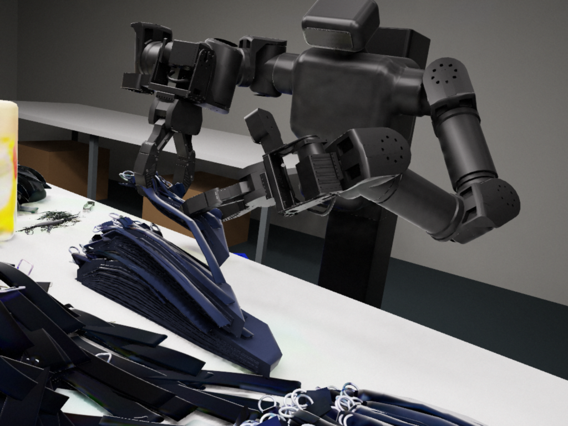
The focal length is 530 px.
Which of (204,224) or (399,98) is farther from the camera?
(399,98)

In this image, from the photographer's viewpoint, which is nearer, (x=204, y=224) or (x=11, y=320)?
(x=11, y=320)

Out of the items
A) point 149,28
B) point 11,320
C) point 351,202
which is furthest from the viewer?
point 351,202

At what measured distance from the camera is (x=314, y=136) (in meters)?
0.784

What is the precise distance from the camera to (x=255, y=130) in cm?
81.6

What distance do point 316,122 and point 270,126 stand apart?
41.3 cm

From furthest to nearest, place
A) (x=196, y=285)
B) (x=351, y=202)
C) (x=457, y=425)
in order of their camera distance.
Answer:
(x=351, y=202), (x=196, y=285), (x=457, y=425)

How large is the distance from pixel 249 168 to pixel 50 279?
0.477 m

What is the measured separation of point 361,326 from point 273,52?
702 mm

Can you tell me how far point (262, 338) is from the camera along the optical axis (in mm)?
815

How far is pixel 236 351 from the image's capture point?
0.777 m

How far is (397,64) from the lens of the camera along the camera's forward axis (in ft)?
3.732

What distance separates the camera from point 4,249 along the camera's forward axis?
112.6 cm

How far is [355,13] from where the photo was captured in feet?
3.560

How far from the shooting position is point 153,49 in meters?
1.061

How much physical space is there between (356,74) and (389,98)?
88 millimetres

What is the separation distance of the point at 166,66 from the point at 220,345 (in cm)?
50.6

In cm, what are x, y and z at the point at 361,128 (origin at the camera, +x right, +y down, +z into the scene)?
(11.2, -12.2, 76.3)

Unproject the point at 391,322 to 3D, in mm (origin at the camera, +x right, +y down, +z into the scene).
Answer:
(207, 212, 1017)

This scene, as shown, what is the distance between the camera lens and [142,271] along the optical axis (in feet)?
2.929

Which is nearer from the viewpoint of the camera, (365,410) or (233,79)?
(365,410)

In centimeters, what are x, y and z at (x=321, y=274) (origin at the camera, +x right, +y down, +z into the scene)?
(10.7, 17.6, 151.0)

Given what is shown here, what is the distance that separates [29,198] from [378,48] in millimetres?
1041
